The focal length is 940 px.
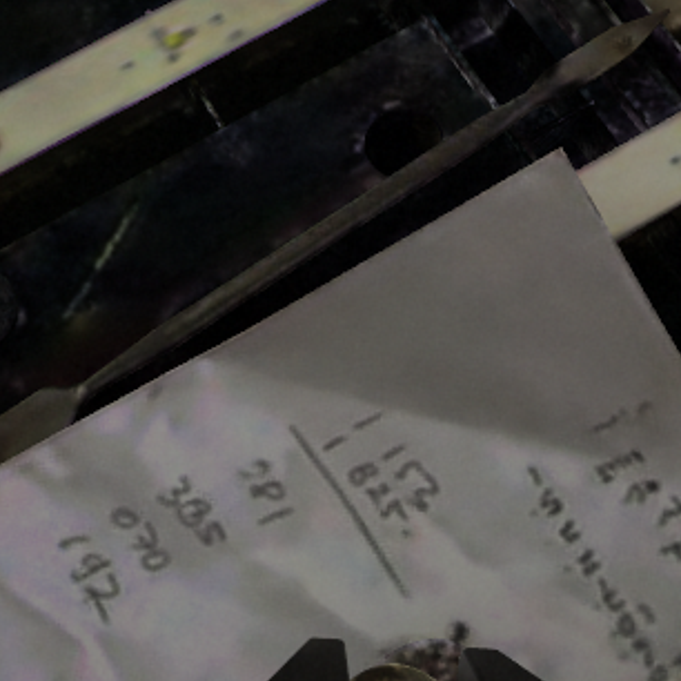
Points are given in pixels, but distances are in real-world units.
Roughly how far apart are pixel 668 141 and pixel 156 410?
0.372 feet

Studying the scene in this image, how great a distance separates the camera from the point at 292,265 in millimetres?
182

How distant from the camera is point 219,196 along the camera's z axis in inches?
7.63

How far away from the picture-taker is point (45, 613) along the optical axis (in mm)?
156

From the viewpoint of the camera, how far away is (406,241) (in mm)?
171

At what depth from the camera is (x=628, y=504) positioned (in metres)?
0.17

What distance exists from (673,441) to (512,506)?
0.101ft

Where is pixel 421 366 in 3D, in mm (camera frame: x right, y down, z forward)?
(14, 5, 172)

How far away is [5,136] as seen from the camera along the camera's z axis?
19.0 cm

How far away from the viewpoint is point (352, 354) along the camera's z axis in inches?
6.80

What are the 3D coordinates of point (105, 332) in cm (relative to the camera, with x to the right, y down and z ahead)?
(-4.6, -0.1, 18.3)

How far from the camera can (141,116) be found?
212 mm

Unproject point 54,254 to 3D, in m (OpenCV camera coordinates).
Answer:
(-0.058, -0.017, 0.188)

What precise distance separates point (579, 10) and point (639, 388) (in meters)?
0.09

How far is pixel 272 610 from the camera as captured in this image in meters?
0.16
